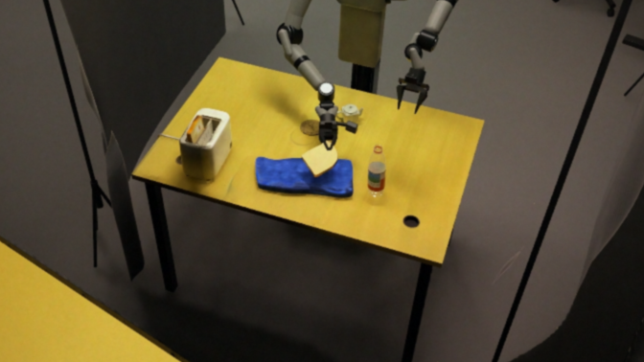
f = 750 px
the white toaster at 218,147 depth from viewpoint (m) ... 2.7
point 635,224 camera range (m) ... 3.6
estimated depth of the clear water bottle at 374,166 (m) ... 2.6
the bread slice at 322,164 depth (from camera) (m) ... 2.7
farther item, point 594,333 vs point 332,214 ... point 594,333
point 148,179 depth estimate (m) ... 2.7
